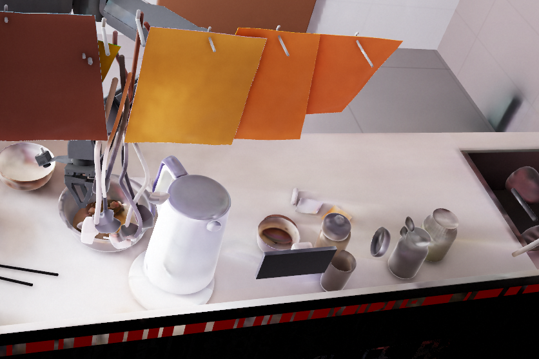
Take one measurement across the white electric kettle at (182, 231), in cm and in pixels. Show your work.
Actual size ~ 26.6 cm
Opposite edges: (168, 291), (197, 174)
Apparent size = sqrt((197 - 168)**2 + (291 - 174)**2) = 121 px
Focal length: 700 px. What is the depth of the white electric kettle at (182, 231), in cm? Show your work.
Distance = focal length * actual size / apparent size = 700 * 26.6 / 121 = 153.9 cm
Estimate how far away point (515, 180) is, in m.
2.27
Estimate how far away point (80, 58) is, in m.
0.99
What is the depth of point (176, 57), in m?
1.07
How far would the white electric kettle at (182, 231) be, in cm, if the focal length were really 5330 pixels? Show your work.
Distance = focal length * actual size / apparent size = 5330 * 26.6 / 121 = 1171.7 cm
